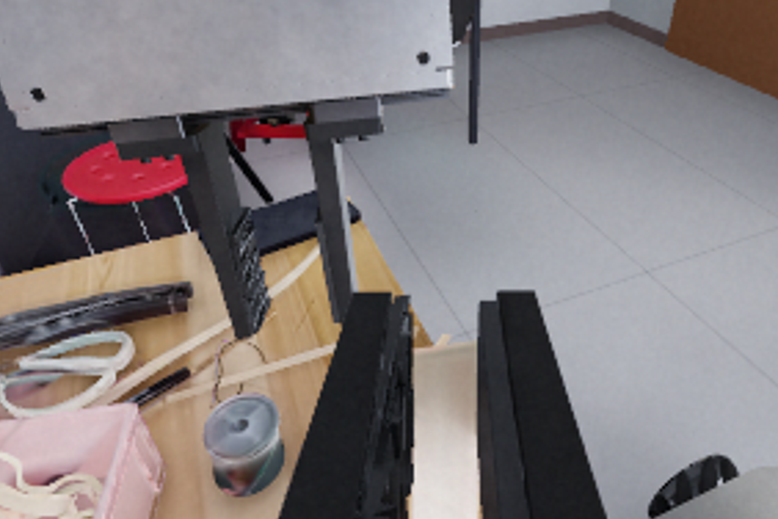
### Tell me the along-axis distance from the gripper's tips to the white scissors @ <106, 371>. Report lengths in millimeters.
259

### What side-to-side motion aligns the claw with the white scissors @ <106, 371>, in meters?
left by 0.256

